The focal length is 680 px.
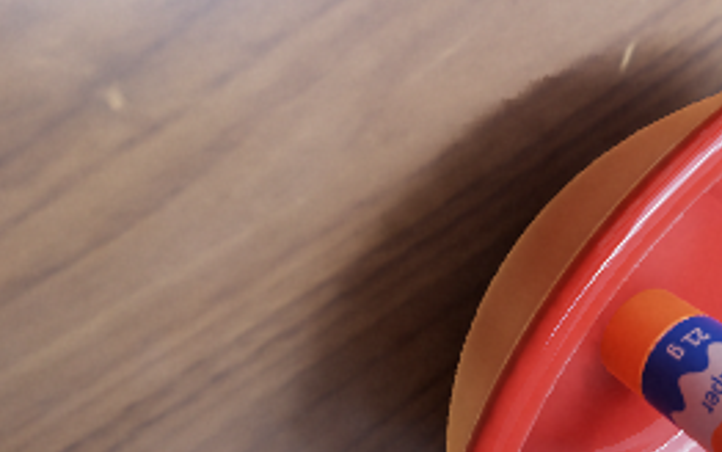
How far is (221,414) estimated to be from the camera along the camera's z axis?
0.431 feet

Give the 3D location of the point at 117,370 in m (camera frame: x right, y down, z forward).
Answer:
(-0.040, 0.025, 0.121)

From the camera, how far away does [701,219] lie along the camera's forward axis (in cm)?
15.7

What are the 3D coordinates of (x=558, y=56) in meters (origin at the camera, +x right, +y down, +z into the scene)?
(0.039, -0.032, 0.129)

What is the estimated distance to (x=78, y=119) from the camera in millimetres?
107

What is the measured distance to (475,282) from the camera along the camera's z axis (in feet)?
0.463

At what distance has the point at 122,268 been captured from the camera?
116 millimetres

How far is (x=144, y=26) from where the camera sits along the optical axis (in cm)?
10.5

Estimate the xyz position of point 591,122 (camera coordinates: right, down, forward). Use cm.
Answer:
(4.9, -2.1, 13.7)

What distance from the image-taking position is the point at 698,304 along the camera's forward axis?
0.168 meters

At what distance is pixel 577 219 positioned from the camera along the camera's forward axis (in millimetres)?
97

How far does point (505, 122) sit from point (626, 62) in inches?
1.18

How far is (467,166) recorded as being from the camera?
13.1cm
